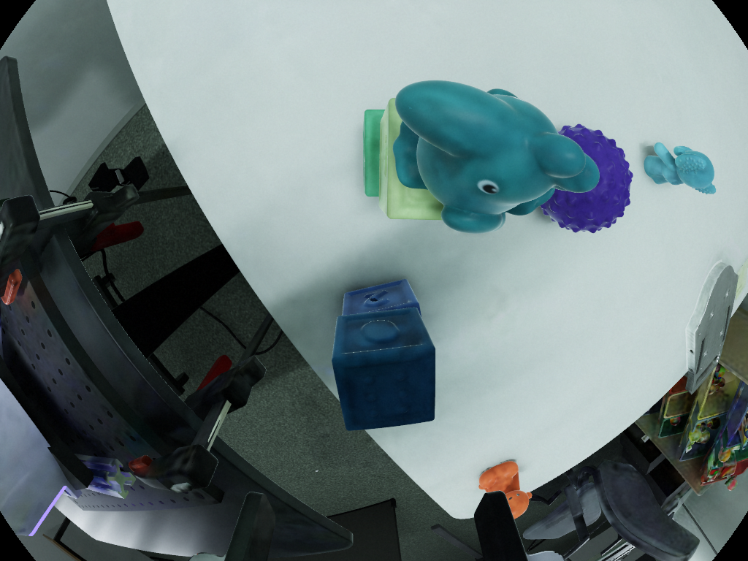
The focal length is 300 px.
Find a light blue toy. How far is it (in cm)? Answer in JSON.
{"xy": [697, 169], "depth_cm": 14.9}
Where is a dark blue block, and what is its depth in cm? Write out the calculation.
Position in the image: (367, 357)
Edges: (334, 374), (435, 363)
Size in pixels = sqrt((435 - 334)**2 + (374 - 363)**2) = 102 px
True size ~ 5.3 cm
Depth = focal length * true size / size in pixels = 300 * 5.3 / 102 = 15.6 cm
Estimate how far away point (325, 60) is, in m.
0.19
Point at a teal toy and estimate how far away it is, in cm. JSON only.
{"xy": [440, 144], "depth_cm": 6.8}
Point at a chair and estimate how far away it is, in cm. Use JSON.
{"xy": [616, 480], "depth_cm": 77.7}
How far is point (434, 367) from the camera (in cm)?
15.4
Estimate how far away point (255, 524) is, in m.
0.07
